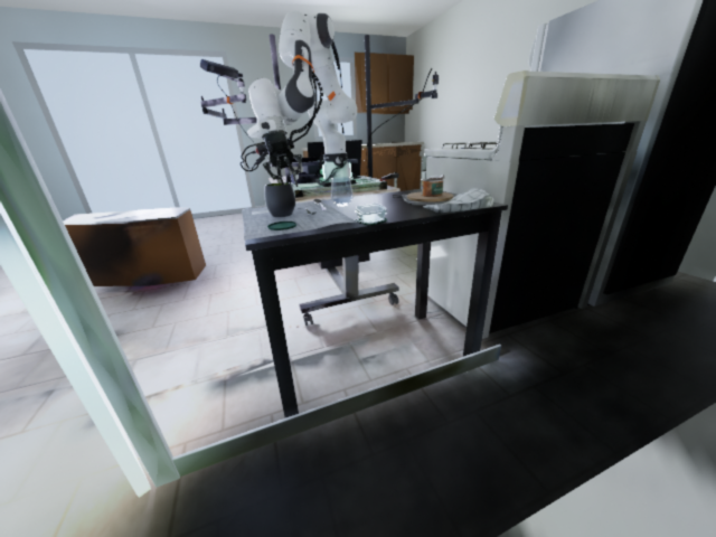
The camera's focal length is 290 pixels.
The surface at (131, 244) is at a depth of 214.9 cm.
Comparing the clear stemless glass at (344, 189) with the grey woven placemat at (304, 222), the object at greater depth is the clear stemless glass.
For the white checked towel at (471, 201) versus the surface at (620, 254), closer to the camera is the white checked towel at (471, 201).
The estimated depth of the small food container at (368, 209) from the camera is 95.7 cm.
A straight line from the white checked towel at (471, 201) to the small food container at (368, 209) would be 35.7 cm long.
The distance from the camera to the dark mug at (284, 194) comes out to 97.6 cm.
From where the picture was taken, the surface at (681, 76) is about 123.1 cm away.
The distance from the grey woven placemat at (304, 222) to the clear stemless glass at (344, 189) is 25.0 cm.
